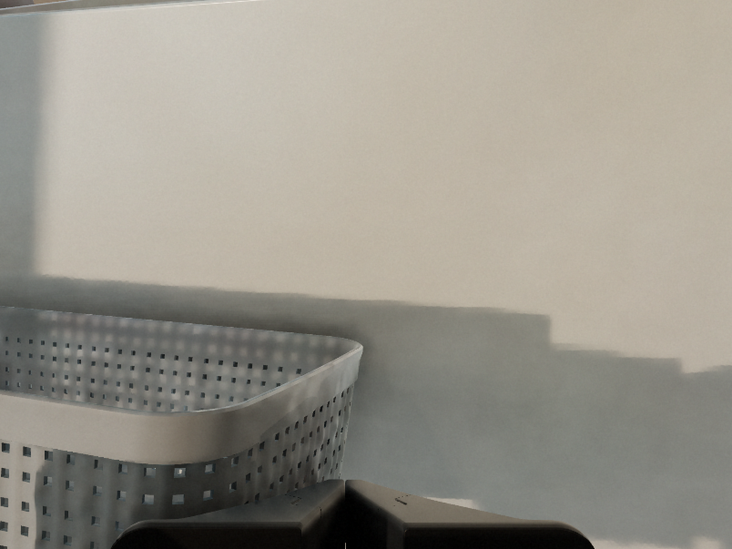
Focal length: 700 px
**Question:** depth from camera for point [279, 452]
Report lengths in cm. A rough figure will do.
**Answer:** 15 cm

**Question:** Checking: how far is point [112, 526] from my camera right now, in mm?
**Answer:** 123 mm

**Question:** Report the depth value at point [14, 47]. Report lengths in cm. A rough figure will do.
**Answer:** 21 cm

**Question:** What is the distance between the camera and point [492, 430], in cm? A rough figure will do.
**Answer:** 22 cm

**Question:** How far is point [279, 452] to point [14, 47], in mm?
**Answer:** 155 mm

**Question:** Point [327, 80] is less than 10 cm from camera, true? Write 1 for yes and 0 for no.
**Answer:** 0

